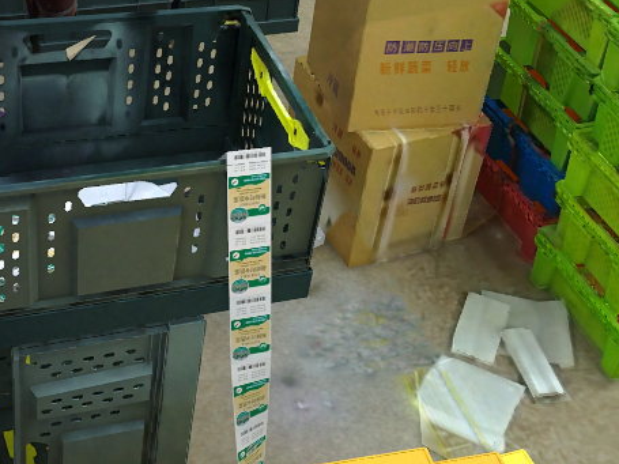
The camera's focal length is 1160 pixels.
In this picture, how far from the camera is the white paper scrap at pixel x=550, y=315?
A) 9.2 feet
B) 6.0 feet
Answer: A
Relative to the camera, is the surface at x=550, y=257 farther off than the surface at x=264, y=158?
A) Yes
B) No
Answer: A
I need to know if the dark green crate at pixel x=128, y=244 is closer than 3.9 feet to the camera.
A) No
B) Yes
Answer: A
